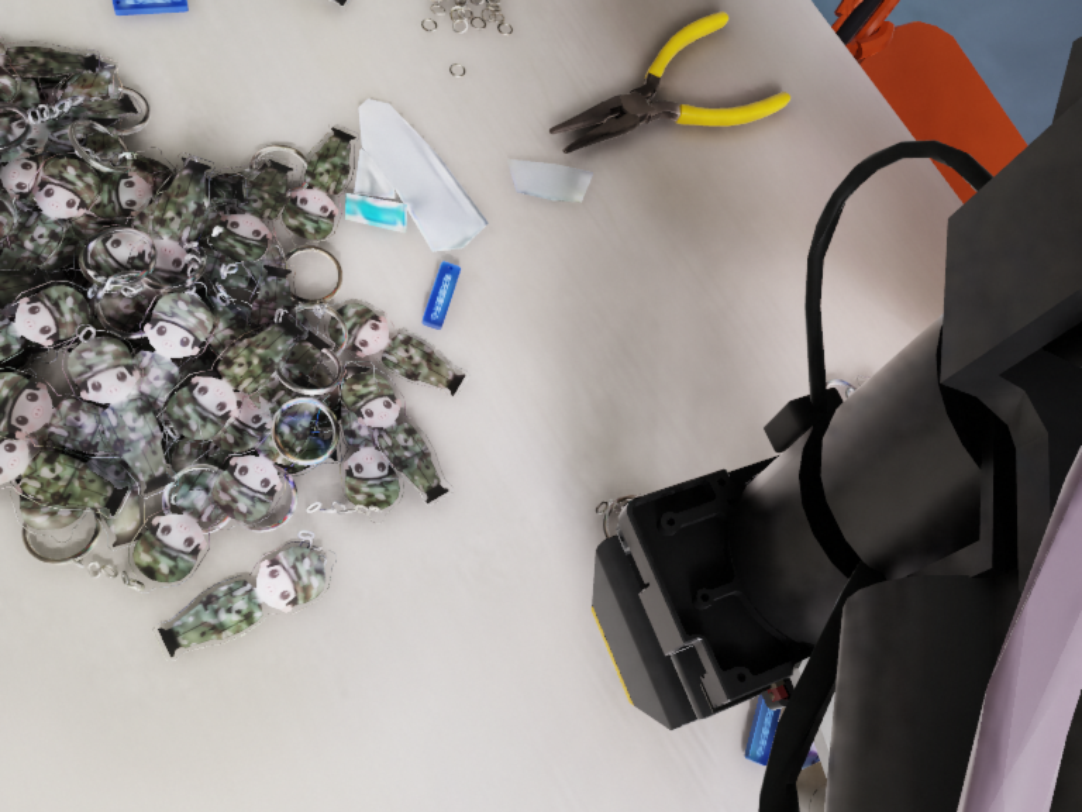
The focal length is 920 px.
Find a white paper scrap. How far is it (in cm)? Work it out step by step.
Location: (530, 182)
Edge pixels: (511, 176), (587, 186)
Apparent size = √((587 − 511)² + (186 − 176)²) = 77 px
Physical size ≈ 3.5 cm
Distance from the camera = focal length × physical size ÷ apparent size = 920 × 3.5 ÷ 77 = 41.8 cm
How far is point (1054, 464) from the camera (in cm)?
13.9
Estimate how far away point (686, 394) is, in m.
0.391
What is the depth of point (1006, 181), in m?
0.150
